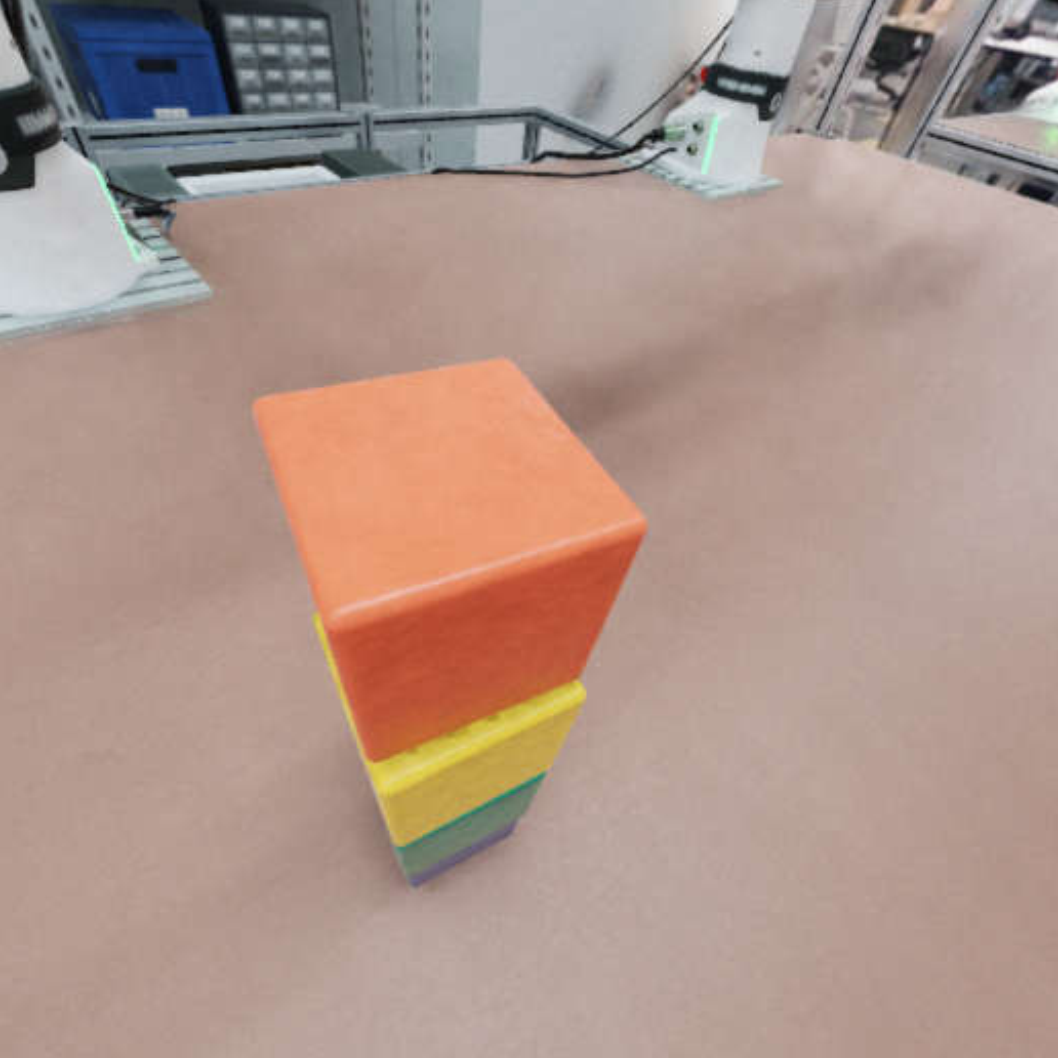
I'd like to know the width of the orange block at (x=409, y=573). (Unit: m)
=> 0.048
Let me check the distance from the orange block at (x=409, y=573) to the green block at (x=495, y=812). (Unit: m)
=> 0.124
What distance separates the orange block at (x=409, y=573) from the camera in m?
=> 0.068
